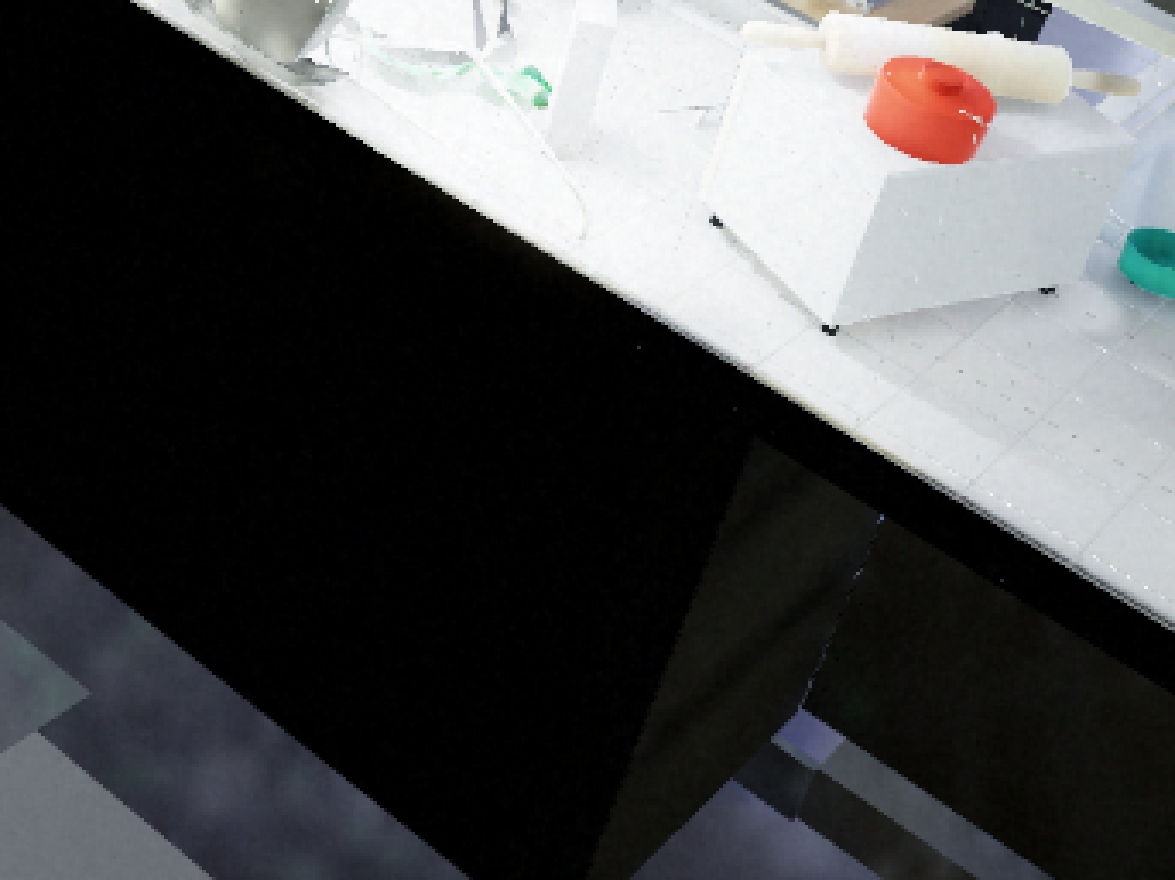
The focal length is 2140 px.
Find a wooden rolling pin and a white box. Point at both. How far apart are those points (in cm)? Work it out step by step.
Wooden rolling pin: at (1002, 56), depth ≈ 212.6 cm
White box: at (1046, 207), depth ≈ 214.1 cm
Difference across the image ≈ 15.8 cm
Depth difference = 214.1 − 212.6 = 1.5 cm
Total distance = √(difference across the image² + depth difference²) = √(15.8² + 1.5²) = 15.9 cm
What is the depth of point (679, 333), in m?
2.044
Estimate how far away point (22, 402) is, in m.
2.762
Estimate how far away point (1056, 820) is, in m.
2.679
